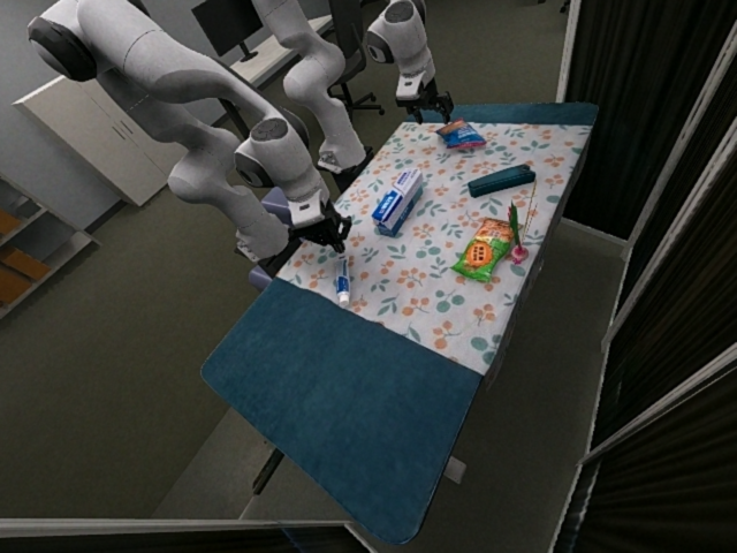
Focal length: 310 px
[request] In terms of distance to the camera, which is greater: the dark teal container seen at (487,181) or pixel (266,158)?
[reply] dark teal container seen at (487,181)
[request] Estimate, in the real 3D scene, the distance from the colourful feathered ornament seen at (516,254) to the blue snack bag seen at (457,135). Give it in mm. Digits only.
[reply] 559
[request] How far away does the colourful feathered ornament seen at (516,254) sit from the point where this was shot in mm? Digits only.
[reply] 776
